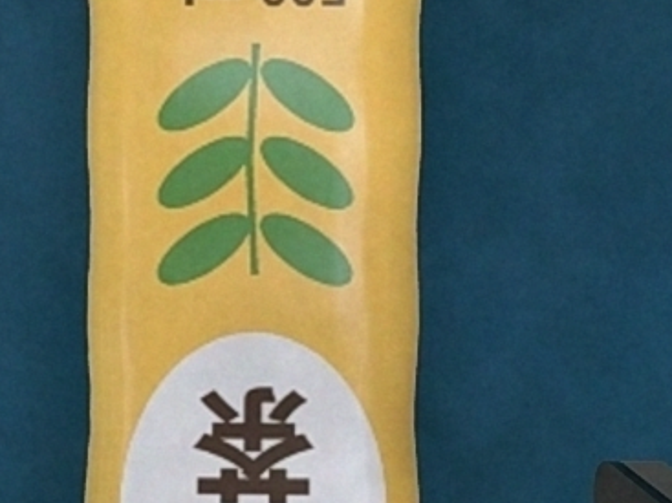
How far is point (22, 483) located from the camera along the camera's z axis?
0.751 feet

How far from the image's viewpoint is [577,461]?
24.1cm

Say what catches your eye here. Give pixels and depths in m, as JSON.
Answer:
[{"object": "yellow tea bottle", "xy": [238, 85], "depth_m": 0.169}]

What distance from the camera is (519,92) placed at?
231 millimetres

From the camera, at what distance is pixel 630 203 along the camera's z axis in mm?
236

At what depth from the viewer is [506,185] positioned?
0.764 feet

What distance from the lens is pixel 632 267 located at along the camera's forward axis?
0.237 meters

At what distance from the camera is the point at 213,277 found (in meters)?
0.172

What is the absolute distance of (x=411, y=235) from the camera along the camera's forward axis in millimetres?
180
